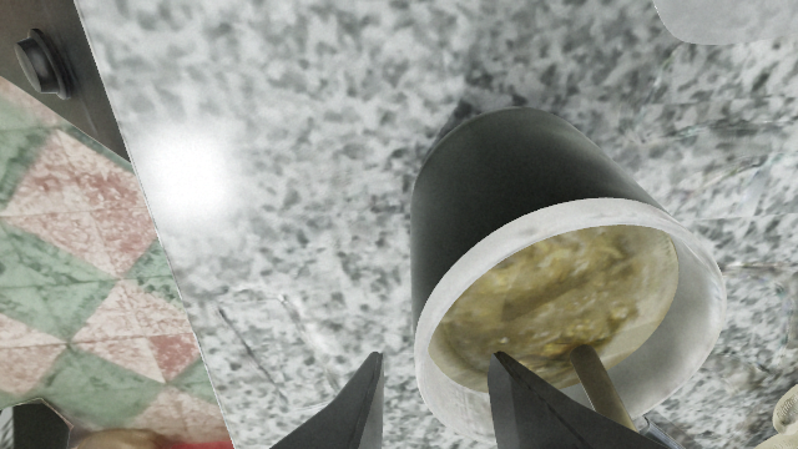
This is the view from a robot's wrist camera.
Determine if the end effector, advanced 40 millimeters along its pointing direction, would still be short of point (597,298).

no

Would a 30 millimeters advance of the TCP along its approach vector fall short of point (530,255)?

no

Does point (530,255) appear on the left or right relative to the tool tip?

right

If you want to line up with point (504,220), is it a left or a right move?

right

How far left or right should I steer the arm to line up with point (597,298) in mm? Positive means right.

+43

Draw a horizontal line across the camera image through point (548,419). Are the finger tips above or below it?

above

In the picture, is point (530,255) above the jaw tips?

yes

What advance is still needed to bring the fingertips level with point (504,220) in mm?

14

